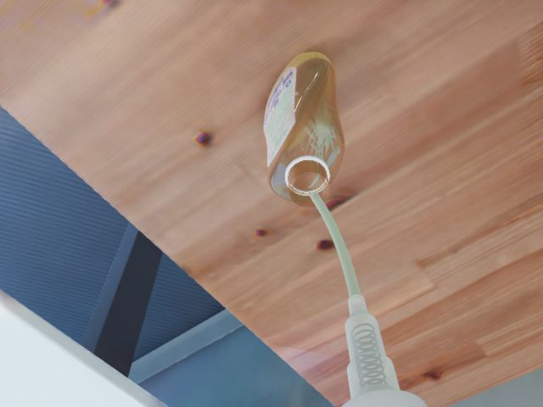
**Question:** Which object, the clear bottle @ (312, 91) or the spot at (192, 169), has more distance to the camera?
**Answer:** spot at (192, 169)

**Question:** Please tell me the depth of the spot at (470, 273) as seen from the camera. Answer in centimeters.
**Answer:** 49.3

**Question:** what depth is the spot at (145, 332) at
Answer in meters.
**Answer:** 1.587

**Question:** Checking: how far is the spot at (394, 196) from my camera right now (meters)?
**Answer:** 0.444

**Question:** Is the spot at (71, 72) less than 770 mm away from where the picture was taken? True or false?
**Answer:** True.

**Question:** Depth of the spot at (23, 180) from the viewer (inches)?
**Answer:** 50.6

